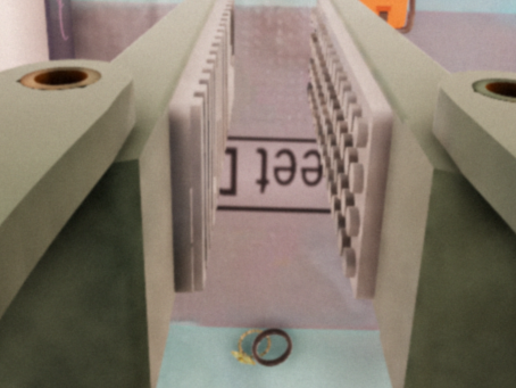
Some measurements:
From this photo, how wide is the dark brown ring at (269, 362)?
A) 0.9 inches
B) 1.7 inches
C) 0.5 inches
A)
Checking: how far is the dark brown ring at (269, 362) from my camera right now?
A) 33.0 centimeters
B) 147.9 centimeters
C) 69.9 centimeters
A)
